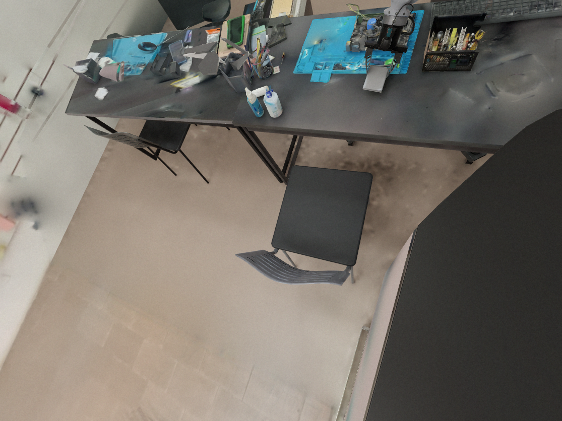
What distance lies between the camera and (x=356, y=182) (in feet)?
4.281

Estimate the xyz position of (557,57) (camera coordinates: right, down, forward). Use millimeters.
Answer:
(867, -485, 884)

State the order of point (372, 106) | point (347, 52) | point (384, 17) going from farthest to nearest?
point (347, 52), point (372, 106), point (384, 17)

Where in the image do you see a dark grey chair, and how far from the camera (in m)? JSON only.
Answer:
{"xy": [320, 199], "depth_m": 1.334}

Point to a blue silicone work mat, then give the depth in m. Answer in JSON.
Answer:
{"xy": [321, 51], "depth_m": 1.177}

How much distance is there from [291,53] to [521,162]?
41.04 inches

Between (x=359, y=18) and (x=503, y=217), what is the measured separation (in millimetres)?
1033

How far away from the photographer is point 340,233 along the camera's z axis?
125.5 cm

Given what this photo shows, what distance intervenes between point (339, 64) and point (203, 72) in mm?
614

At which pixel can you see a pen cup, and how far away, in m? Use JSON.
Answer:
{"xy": [261, 68], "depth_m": 1.170}

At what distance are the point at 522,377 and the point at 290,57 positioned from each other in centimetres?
129.9

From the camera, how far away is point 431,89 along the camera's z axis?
3.203 feet

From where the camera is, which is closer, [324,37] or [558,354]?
[558,354]

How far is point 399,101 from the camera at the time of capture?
99.9cm

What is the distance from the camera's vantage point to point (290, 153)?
1.963 metres

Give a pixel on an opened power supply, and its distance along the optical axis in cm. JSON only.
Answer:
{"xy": [445, 46], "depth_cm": 99.6}

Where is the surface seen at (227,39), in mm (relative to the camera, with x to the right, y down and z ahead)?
(-228, -716, 1092)

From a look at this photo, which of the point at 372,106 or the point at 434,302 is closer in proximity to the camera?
the point at 434,302

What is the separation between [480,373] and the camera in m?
0.443

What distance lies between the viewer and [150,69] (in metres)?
1.487

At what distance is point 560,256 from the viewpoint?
45.7cm
